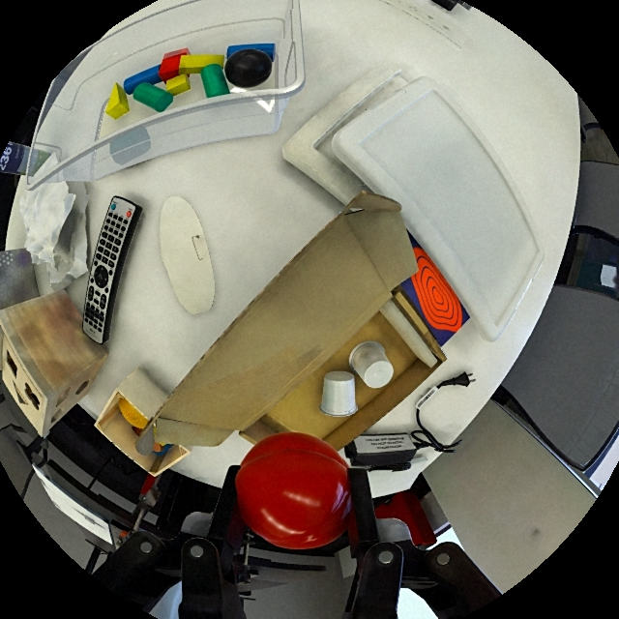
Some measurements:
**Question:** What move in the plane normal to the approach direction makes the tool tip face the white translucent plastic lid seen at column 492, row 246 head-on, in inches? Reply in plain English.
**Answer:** 9.4 inches right and 4.4 inches up to line up with the white translucent plastic lid seen at column 492, row 246.

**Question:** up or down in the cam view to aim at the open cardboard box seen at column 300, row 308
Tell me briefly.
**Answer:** Up.

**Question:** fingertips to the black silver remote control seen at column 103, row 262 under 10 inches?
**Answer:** No.

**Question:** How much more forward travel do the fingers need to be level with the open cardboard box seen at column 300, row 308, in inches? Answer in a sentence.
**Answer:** That'd be 4.5 inches.

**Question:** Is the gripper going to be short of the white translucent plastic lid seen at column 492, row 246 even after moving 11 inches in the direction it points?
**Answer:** No.

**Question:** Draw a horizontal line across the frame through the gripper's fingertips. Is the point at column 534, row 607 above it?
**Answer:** No.

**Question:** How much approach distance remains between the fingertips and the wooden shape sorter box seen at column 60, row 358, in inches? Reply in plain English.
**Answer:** The wooden shape sorter box seen at column 60, row 358: 3.6 inches.

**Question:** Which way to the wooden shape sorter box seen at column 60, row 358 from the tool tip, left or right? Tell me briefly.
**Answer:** Left, as far as I can tell.

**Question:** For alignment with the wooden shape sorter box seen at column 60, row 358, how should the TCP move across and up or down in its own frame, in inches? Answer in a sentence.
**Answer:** To line the gripper up with the wooden shape sorter box seen at column 60, row 358 in its own frame, it should move 12.5 inches left and 0.6 inches down.

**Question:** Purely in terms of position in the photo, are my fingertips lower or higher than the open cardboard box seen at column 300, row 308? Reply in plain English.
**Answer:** The fingertips are lower in the photo.

